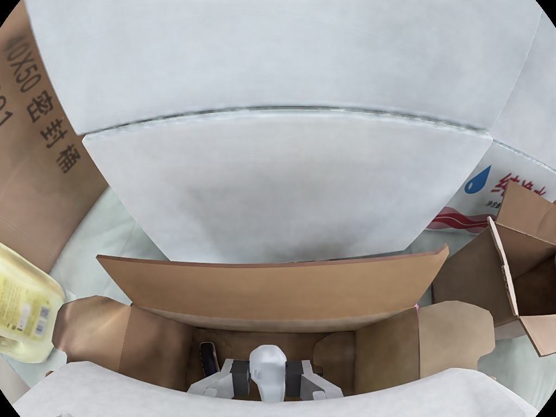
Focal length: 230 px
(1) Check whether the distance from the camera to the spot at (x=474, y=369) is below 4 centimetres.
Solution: Nope.
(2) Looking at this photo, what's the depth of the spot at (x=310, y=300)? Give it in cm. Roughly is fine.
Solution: 12 centimetres.
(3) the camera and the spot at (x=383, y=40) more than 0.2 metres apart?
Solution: Nope.
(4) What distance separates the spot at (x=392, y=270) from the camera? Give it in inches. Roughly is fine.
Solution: 4 inches.
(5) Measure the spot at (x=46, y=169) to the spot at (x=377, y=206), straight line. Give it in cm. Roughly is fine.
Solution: 47 centimetres.
